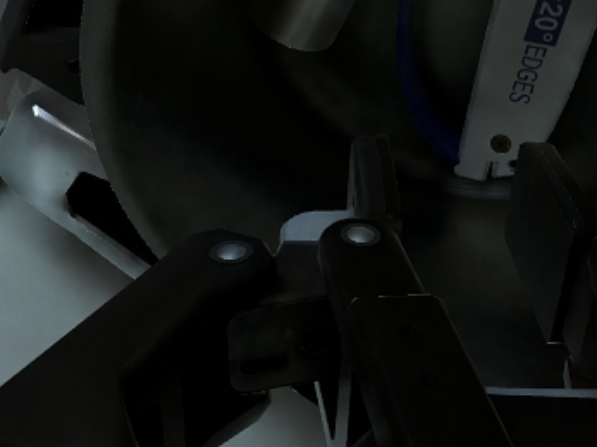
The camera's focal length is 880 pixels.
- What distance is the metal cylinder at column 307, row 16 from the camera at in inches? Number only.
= 10.3
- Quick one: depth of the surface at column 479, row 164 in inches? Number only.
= 11.8
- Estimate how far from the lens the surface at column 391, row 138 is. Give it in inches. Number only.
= 12.5
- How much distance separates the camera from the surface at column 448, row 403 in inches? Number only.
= 3.5
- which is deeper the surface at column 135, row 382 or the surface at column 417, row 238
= surface at column 417, row 238
